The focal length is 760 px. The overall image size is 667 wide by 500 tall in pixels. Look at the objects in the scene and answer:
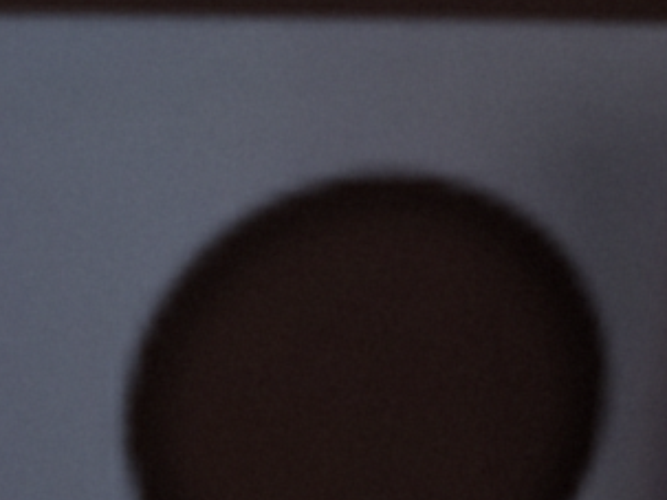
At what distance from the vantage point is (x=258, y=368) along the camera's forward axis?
0.06 metres

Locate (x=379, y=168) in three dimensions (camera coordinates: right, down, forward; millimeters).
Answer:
(3, -6, 55)

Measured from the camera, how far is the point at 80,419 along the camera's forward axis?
0.180 feet

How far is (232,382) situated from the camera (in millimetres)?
56

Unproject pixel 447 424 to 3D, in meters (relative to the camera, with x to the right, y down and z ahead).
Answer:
(0.009, 0.014, 0.058)

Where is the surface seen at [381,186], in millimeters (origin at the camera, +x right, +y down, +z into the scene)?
(3, -5, 55)

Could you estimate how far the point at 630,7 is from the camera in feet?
0.18

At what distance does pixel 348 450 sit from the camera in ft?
0.19

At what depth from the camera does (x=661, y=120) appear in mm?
57

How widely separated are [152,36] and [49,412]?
28 millimetres

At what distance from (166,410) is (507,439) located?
0.03 meters

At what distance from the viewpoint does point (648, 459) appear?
0.200ft

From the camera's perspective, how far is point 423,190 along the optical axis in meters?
0.06

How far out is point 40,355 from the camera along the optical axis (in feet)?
0.18
